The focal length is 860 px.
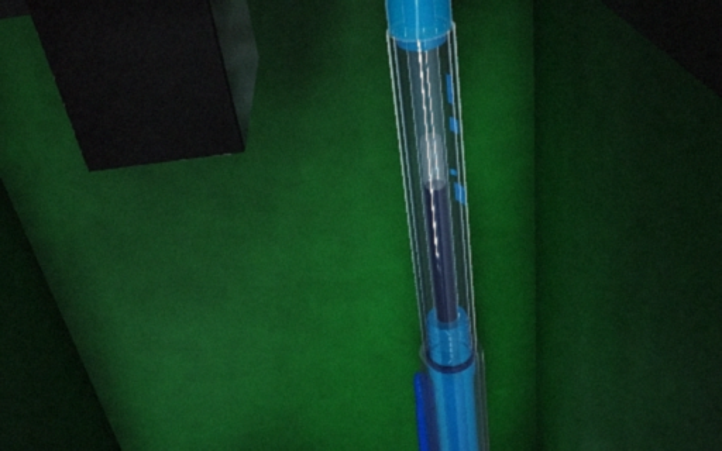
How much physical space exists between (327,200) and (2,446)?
0.07 m

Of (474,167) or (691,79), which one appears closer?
(691,79)

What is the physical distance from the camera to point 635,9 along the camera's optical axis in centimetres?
10.5

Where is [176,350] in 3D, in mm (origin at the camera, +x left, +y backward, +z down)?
(39, -181, 26)

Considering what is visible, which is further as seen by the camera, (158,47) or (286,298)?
(286,298)

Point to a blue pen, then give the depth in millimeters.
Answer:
[429, 127], 139 millimeters

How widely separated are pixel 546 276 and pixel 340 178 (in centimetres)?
4.4

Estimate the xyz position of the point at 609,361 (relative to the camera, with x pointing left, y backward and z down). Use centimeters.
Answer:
(-4.1, -14.1, 2.2)

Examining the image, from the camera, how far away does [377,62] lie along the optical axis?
14.4 cm

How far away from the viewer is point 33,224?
0.16 metres

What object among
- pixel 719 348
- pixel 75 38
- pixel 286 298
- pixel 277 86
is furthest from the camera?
pixel 286 298

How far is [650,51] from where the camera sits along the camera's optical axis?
103 millimetres

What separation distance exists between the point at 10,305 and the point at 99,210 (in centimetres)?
2.3

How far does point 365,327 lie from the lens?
0.18 m

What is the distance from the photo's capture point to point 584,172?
0.437ft

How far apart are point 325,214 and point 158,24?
87 mm

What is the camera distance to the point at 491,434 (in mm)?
200

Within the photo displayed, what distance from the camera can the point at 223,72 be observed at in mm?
80
